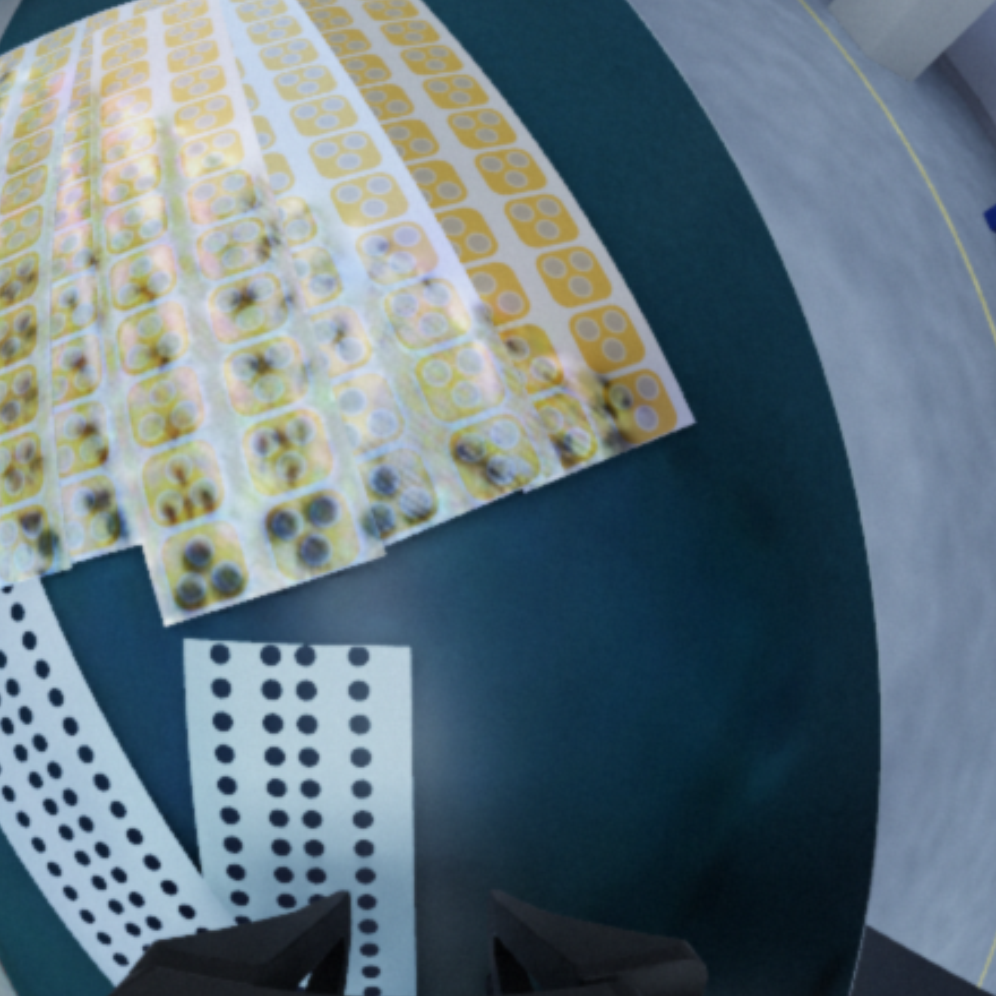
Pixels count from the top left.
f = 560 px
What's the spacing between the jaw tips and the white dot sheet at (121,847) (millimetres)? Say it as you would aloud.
One hundred twenty-three millimetres.

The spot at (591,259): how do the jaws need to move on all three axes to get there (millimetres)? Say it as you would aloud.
Seventy-three millimetres right, two hundred twenty-two millimetres up and fifty-nine millimetres forward.

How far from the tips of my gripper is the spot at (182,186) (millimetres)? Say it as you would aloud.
Two hundred seventy-nine millimetres.

